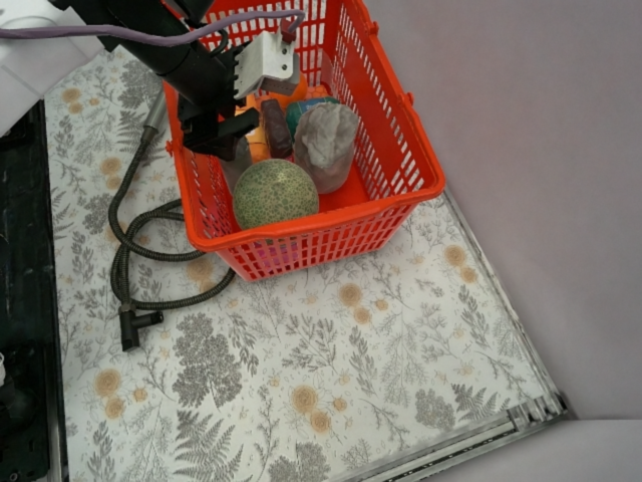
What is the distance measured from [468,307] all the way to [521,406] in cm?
16.7

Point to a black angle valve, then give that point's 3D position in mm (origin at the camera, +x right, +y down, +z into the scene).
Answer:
(130, 317), at (-298, 120, 627)

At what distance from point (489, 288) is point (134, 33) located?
63.4 centimetres

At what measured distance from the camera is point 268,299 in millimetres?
677

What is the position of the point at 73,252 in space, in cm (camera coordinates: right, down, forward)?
(-43.7, 2.0, 70.5)

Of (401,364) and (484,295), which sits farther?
(484,295)

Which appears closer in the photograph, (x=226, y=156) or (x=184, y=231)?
(x=226, y=156)

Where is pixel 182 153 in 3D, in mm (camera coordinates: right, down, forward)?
(-178, -112, 511)

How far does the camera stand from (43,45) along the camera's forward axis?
11.78 inches

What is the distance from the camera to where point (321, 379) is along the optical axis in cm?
62.7

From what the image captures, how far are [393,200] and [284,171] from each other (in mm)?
161

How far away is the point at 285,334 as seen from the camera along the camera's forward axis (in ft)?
2.145

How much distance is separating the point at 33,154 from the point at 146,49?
576mm

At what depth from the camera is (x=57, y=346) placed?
0.649m

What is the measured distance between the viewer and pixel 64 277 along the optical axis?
27.00 inches

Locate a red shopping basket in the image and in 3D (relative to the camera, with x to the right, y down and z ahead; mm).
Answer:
(354,216), at (40, -29, 469)

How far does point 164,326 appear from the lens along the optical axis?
65.5 cm

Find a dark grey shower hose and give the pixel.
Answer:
(127,246)

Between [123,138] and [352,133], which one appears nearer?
[352,133]

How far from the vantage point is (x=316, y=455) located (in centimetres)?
58.3
